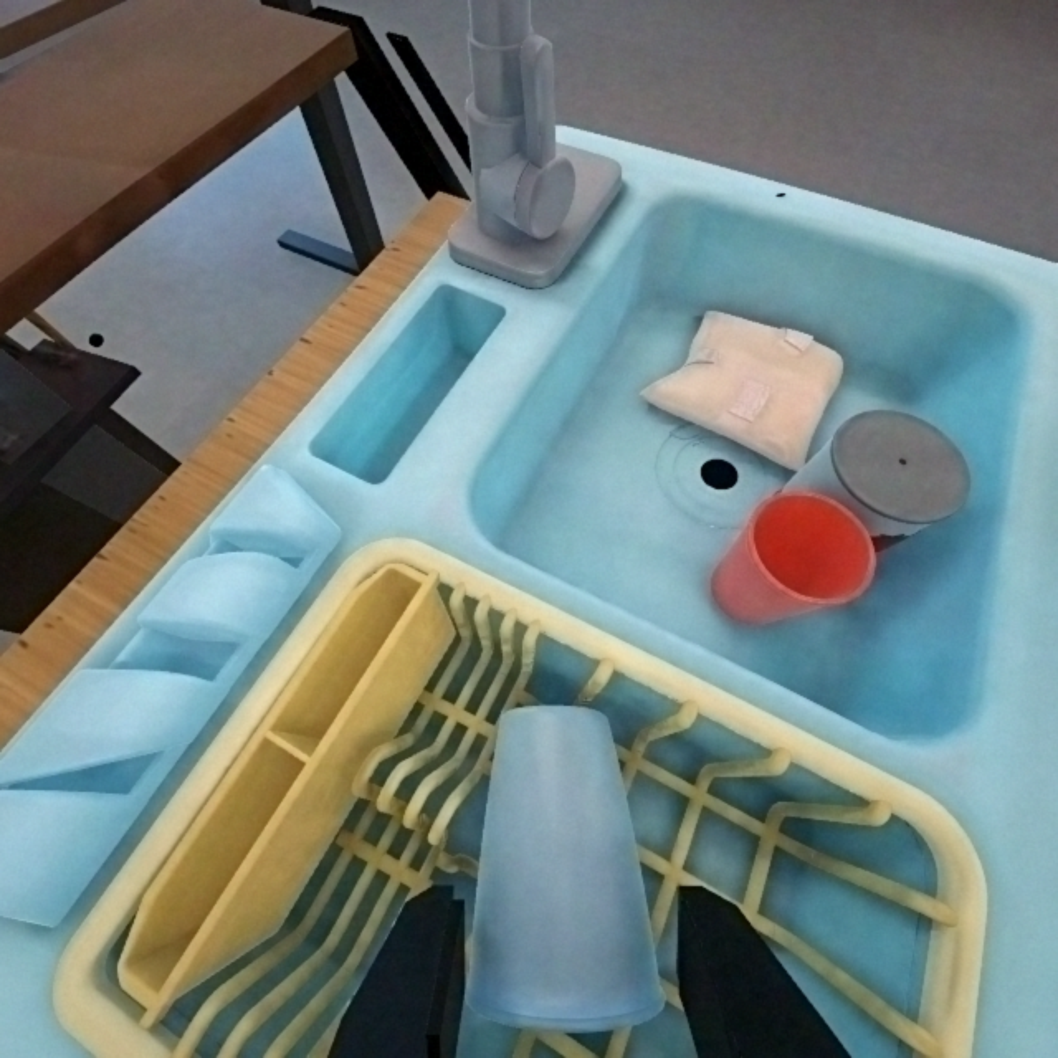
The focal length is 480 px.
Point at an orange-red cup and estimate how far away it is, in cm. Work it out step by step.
Location: (825, 562)
Edges: (773, 496), (803, 611)
Size in pixels = sqrt((803 - 773)**2 + (611 - 496)**2) = 119 px
Physical size ~ 4.0 cm
Depth = focal length * physical size / size in pixels = 480 * 4.0 / 119 = 16.1 cm
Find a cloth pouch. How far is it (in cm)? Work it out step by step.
Location: (719, 389)
Edges: (689, 350), (823, 412)
Size in pixels = sqrt((823 - 689)**2 + (412 - 350)**2) = 148 px
Physical size ~ 7.1 cm
Depth = focal length * physical size / size in pixels = 480 * 7.1 / 148 = 23.0 cm
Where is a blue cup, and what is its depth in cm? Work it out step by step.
Location: (548, 777)
Edges: (479, 869), (640, 869)
Size in pixels = 640 - 479 = 161 px
Physical size ~ 4.4 cm
Depth = focal length * physical size / size in pixels = 480 * 4.4 / 161 = 13.1 cm
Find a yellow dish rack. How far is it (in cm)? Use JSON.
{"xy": [268, 848], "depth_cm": 11.8}
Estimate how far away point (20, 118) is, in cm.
26.5
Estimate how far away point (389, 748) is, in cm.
14.3
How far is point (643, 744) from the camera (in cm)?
17.1
